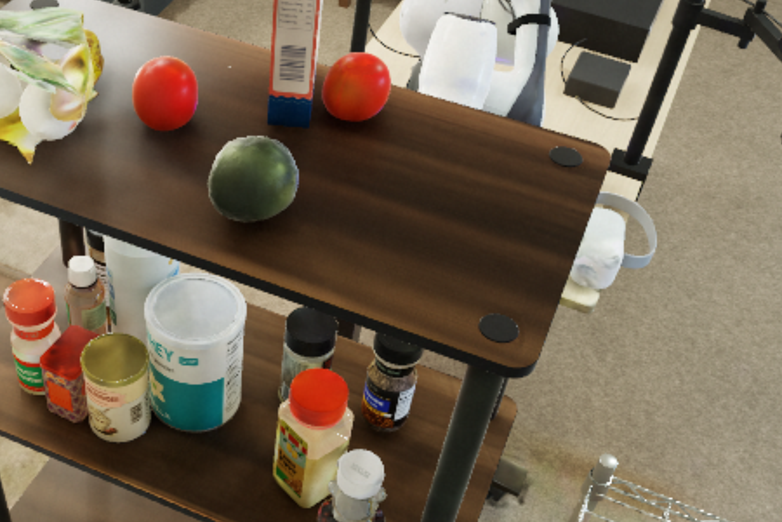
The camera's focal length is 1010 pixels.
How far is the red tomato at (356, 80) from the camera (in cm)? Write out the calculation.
Actual span ~ 5.8 cm
Endpoints: (356, 52), (356, 121)
Span in the image = 121 - 52 = 69 px
Depth = focal length * actual span / span in the image = 1010 * 5.8 / 69 = 84.9 cm
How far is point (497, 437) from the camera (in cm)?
110.1
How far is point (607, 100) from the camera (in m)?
2.15
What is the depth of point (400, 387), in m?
1.04
